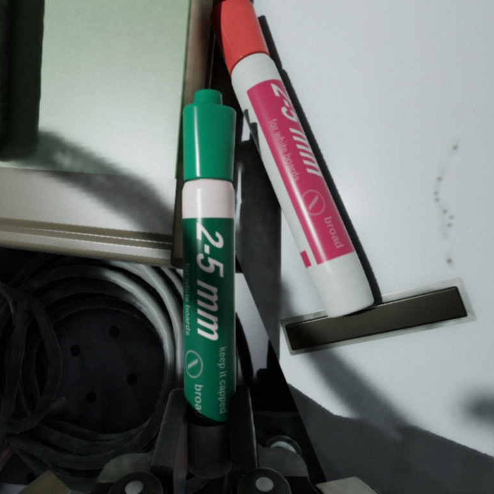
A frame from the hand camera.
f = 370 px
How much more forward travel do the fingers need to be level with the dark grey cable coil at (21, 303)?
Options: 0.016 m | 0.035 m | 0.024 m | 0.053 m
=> 0.053 m
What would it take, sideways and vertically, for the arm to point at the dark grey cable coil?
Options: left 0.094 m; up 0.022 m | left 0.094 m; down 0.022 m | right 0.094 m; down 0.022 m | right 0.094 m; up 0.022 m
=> left 0.094 m; up 0.022 m
